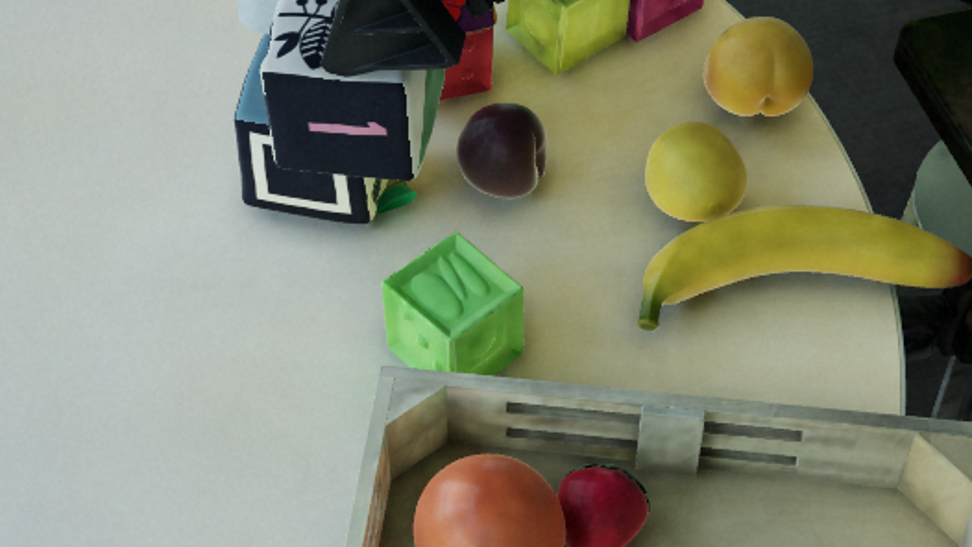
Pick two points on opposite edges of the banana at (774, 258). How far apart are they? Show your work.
True size: about 16.1 cm
Edges: (643, 277), (936, 235)
Size in the image = sqrt((936 - 643)^2 + (277 - 235)^2) = 296 px
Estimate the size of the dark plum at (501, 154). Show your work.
True size: about 5.5 cm
Edges: (501, 102), (501, 197)
Size in the image = 197 - 102 = 95 px
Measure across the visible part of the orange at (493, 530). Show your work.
True size: about 7.2 cm
Edges: (414, 530), (565, 530)
Size in the image = 565 - 414 = 151 px
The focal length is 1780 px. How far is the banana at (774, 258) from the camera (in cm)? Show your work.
Distance = focal length * true size / size in the image = 1780 * 16.1 / 296 = 96.8 cm
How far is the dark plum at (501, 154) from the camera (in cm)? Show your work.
Distance = focal length * true size / size in the image = 1780 * 5.5 / 95 = 103.1 cm
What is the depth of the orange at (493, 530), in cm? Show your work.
Distance = focal length * true size / size in the image = 1780 * 7.2 / 151 = 84.9 cm
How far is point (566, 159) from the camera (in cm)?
106.6
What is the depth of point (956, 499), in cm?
85.6
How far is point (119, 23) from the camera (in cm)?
117.7
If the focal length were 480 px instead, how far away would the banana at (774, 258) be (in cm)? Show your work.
Distance = focal length * true size / size in the image = 480 * 16.1 / 296 = 26.1 cm
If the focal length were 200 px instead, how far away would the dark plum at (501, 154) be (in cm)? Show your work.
Distance = focal length * true size / size in the image = 200 * 5.5 / 95 = 11.6 cm
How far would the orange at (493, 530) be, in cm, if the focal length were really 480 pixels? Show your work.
Distance = focal length * true size / size in the image = 480 * 7.2 / 151 = 22.9 cm
